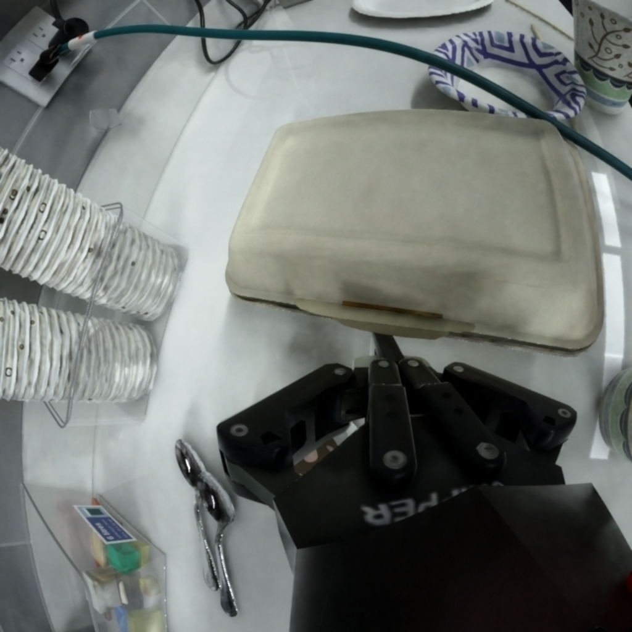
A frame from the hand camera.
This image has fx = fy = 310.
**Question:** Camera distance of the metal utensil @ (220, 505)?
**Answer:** 22.8 cm.

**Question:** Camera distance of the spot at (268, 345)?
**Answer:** 24.5 cm.

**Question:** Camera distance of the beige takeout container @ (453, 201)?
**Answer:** 13.0 cm.

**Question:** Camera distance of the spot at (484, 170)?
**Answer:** 12.9 cm.

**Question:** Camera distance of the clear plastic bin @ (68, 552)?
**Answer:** 15.9 cm.

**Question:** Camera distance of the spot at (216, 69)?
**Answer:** 42.0 cm.

